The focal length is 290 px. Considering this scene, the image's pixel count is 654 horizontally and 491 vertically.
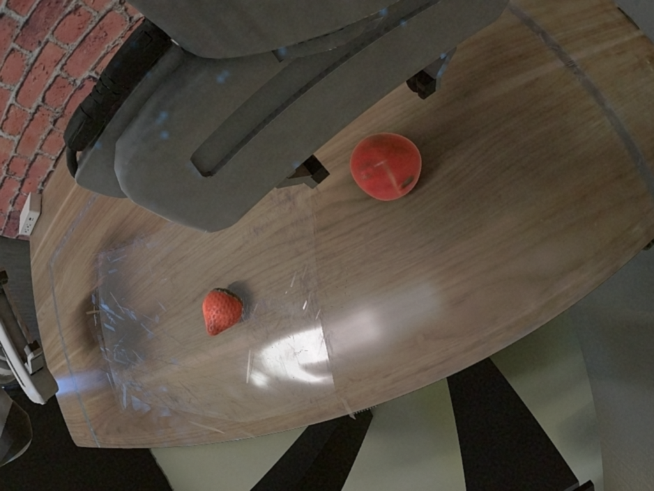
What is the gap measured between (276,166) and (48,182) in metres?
0.93

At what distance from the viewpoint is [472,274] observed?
236 millimetres

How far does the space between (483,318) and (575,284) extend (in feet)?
0.33

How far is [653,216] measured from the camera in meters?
0.17

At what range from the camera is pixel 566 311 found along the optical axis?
86.4cm

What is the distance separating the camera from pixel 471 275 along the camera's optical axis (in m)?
0.24

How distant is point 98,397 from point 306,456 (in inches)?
20.90

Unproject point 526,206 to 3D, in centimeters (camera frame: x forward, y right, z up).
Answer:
(22.4, 18.3, 3.6)

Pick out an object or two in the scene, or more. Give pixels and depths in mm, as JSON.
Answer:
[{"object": "white box", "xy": [30, 218], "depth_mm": 545}, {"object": "clear plastic wrap", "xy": [166, 317], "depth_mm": 337}]

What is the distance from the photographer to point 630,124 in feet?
0.59

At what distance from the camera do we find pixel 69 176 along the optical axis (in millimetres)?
502

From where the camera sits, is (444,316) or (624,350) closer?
(444,316)

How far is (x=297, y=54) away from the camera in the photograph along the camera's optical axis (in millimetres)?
70

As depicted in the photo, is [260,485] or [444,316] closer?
[444,316]

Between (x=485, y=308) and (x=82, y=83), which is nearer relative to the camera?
(x=485, y=308)

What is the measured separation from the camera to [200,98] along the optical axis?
6.9 cm

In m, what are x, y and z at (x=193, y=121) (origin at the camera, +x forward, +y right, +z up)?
(0.074, -0.039, 0.036)

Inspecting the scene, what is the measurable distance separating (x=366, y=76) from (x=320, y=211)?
18.9 cm
